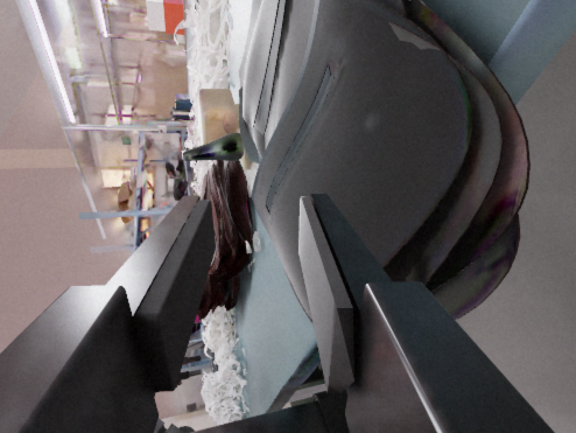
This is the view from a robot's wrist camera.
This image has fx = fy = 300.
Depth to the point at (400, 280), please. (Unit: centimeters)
~21.5 centimeters.
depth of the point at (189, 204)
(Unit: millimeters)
~69 millimeters.
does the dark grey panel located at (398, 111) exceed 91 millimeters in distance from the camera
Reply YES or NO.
YES.
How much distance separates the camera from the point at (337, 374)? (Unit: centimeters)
~4.0 centimeters.
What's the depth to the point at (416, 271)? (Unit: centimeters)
~20.0 centimeters.
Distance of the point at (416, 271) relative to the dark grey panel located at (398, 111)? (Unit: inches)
~4.0 inches.
